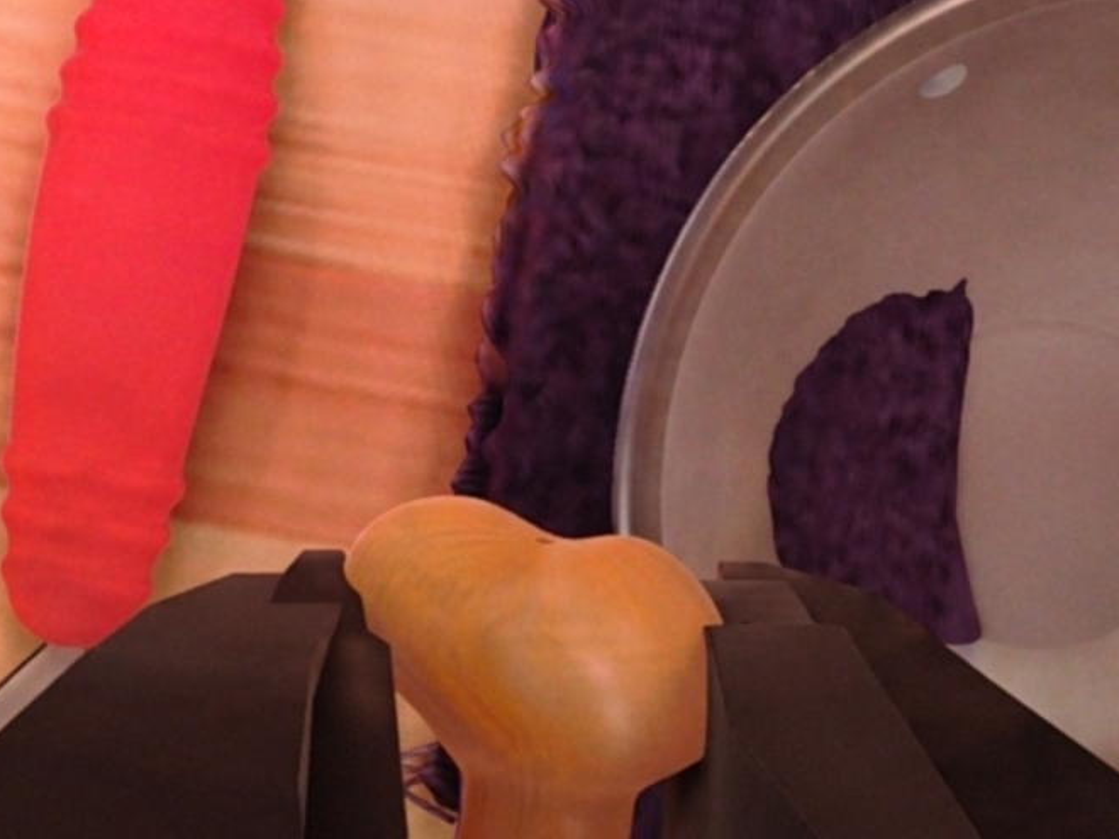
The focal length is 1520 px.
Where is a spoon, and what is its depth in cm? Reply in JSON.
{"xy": [92, 524], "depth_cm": 15.0}
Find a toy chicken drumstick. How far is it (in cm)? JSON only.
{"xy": [534, 680], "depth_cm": 7.4}
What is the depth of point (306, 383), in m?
0.16
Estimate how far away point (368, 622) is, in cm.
8.0
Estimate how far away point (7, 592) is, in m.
0.15
